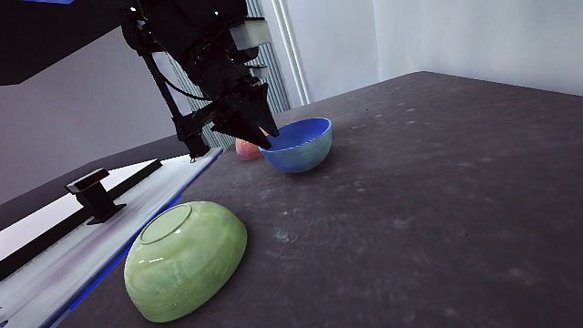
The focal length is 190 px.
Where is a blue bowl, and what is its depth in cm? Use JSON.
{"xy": [306, 145], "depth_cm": 30.4}
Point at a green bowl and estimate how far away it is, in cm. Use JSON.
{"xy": [179, 244], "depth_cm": 19.9}
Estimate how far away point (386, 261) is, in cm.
18.0
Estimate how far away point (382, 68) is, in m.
1.299
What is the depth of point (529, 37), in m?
0.360
